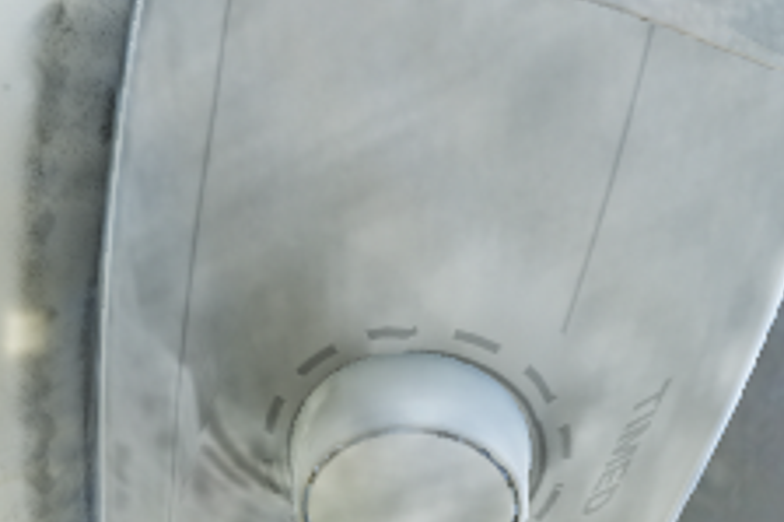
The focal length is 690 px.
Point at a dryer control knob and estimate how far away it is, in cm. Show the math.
Location: (407, 439)
Opposite edges: (294, 471), (527, 471)
Apparent size = 527 - 294 = 233 px
Actual size ≈ 5.2 cm
Distance = focal length × actual size / apparent size = 690 × 5.2 / 233 = 15.4 cm
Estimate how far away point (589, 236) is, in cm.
15.1
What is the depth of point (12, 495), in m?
0.224
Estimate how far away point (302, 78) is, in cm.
14.3
